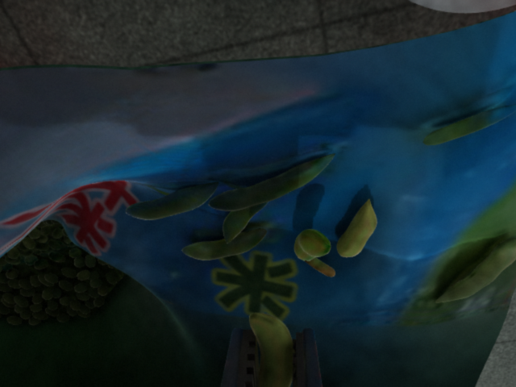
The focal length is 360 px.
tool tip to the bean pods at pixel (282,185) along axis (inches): 1.9
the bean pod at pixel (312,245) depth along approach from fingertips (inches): 1.4
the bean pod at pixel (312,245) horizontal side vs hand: right
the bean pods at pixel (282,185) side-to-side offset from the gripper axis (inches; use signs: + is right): 0.1
